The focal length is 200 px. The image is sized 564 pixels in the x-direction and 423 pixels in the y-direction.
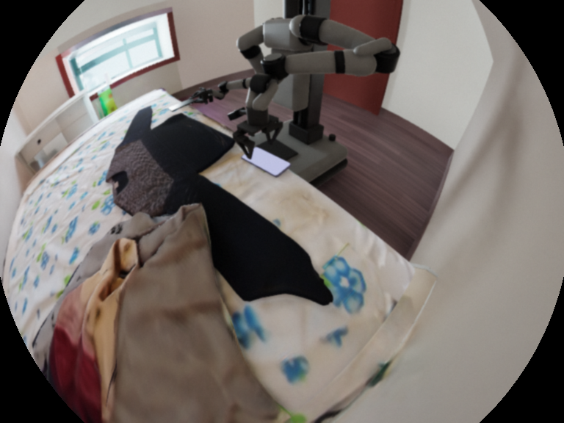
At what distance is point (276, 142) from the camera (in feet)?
3.386

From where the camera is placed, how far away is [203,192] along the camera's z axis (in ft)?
1.652

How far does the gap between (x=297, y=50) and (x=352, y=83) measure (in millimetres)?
1551

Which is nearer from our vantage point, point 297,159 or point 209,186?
point 209,186

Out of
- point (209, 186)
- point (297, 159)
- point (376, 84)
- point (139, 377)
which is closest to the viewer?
point (139, 377)

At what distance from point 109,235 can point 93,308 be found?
0.201 metres

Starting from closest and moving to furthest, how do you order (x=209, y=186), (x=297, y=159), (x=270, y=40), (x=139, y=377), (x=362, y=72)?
(x=139, y=377) → (x=362, y=72) → (x=209, y=186) → (x=270, y=40) → (x=297, y=159)

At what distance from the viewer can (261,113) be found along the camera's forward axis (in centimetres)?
44.8

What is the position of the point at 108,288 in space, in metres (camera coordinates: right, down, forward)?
(-0.320, 0.143, 0.248)

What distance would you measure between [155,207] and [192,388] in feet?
1.481

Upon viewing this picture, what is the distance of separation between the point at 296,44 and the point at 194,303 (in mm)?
816

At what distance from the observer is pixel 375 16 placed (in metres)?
1.031

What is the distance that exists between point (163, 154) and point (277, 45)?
603mm

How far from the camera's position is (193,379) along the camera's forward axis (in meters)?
0.210

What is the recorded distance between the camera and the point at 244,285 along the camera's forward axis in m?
0.359

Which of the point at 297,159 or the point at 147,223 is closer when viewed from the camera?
the point at 147,223

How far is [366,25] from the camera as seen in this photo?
1.157m

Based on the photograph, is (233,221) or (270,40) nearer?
(233,221)

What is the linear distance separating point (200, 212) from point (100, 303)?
0.287 m

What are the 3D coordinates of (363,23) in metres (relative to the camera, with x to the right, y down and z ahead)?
(0.769, -1.768, 1.158)

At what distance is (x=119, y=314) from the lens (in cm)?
23.1

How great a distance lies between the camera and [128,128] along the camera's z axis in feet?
2.675

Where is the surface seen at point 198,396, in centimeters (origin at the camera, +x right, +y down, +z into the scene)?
(-12.8, 28.3, 19.3)
